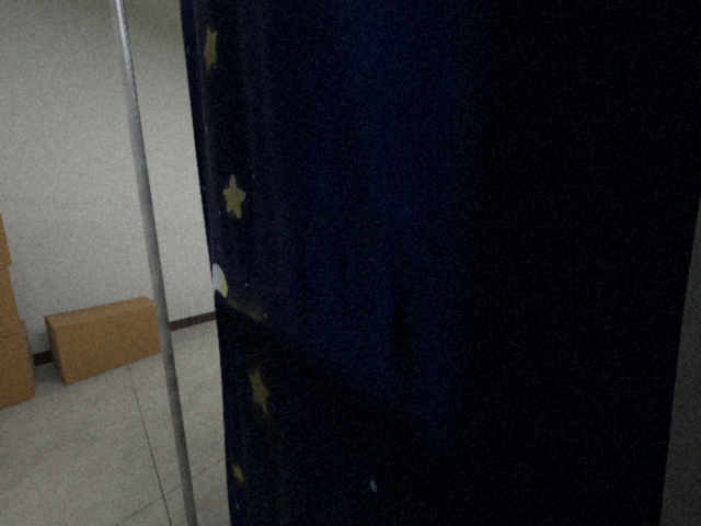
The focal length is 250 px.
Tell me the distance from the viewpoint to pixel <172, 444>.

1097 millimetres

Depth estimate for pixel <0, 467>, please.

1017 millimetres

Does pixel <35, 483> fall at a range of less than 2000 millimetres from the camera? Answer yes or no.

Yes

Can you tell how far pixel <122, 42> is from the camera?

548 millimetres

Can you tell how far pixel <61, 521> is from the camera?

815 millimetres

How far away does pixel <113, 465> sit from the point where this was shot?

1008 millimetres

